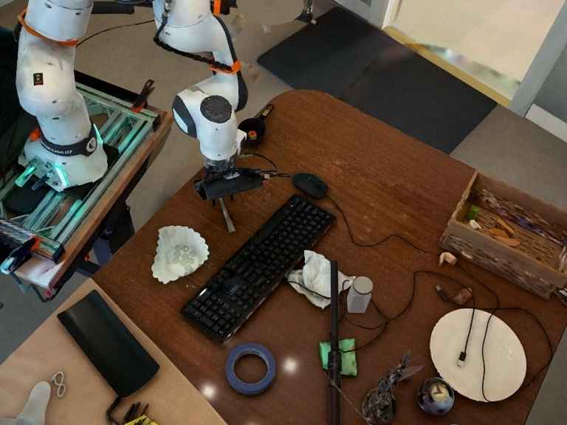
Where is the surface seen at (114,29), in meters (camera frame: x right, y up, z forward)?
(-0.888, 0.957, 3.051)

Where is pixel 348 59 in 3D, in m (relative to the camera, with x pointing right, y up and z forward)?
(0.337, 0.798, 3.035)

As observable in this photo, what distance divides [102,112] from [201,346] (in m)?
0.76

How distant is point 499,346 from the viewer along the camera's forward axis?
1.37 m

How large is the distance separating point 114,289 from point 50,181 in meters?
0.32

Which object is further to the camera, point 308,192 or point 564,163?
point 564,163

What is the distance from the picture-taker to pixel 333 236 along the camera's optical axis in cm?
152.5

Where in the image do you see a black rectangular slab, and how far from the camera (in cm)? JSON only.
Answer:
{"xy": [88, 330], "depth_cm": 132.5}

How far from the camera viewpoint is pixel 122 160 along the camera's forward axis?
5.032ft

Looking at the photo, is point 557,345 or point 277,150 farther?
point 277,150

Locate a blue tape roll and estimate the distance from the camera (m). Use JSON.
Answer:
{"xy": [248, 391], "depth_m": 1.261}

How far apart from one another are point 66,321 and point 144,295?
7.16 inches

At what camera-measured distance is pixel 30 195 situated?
1.46 metres

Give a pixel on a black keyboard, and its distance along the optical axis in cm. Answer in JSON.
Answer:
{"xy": [285, 235], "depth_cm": 149.4}

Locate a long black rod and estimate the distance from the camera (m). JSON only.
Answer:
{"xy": [334, 291], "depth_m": 1.371}

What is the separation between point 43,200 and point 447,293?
1030 millimetres

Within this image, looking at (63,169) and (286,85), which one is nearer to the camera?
(63,169)

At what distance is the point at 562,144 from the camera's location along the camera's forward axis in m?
2.81

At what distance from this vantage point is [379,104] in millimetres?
2867

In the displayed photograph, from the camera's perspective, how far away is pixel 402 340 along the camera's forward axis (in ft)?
4.51

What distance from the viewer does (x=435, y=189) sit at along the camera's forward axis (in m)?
1.63
